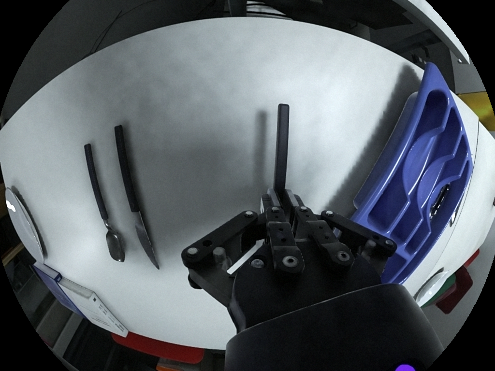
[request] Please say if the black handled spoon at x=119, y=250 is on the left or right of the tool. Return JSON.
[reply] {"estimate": "left"}
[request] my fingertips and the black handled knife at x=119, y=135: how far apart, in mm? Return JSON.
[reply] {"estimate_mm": 193}
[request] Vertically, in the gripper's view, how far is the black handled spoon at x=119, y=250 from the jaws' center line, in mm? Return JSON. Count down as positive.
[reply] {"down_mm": 107}
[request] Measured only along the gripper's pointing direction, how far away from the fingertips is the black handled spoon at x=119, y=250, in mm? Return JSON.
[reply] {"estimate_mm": 16}
